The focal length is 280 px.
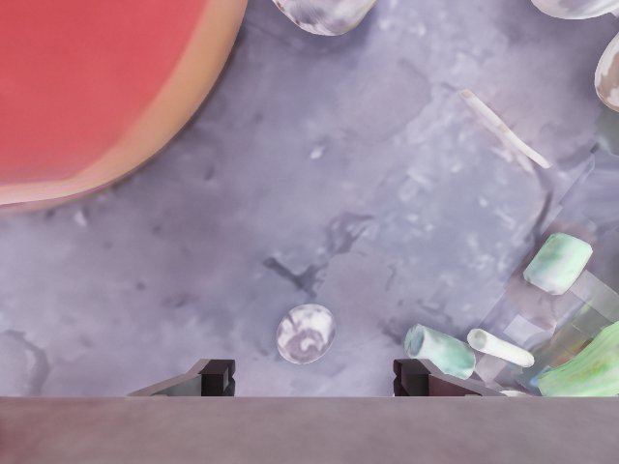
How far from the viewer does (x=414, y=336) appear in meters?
0.143

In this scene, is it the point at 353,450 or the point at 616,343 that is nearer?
the point at 353,450

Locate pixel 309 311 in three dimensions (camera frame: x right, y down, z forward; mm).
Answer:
(0, 42, 149)

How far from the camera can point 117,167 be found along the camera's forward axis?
126 millimetres

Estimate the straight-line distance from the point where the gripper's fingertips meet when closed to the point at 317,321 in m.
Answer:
0.030

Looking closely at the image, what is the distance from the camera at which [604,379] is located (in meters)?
0.127

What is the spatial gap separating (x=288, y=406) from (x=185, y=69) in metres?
0.116

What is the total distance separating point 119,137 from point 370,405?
0.119 m

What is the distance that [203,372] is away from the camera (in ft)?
0.351

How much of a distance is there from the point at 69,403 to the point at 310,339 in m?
0.102

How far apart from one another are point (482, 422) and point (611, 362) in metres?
0.120

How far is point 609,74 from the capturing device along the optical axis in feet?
0.354

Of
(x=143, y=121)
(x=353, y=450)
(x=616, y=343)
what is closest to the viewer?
(x=353, y=450)

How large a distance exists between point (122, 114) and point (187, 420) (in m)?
0.092

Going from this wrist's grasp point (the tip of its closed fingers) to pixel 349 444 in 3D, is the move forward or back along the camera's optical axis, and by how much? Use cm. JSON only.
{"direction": "back", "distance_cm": 6.8}

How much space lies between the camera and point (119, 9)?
2.53 inches

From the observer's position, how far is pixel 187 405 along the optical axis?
68 mm

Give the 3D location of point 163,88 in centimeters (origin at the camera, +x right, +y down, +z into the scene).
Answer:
(-5.2, -5.1, 10.0)

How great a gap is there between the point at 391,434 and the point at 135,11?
0.113 m

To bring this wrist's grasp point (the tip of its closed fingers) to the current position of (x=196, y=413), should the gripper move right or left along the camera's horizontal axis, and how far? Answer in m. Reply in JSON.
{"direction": "left", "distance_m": 0.028}

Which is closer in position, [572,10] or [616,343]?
[572,10]

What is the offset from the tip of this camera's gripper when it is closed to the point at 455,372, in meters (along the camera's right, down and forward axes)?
(0.069, 0.006, 0.014)

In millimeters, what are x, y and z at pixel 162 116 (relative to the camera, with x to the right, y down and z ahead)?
(-59, -47, 114)

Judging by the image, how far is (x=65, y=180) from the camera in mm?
109

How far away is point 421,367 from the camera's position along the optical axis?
0.111 m

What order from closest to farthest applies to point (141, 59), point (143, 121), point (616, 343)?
point (141, 59) → point (143, 121) → point (616, 343)

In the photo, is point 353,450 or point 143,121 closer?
point 353,450
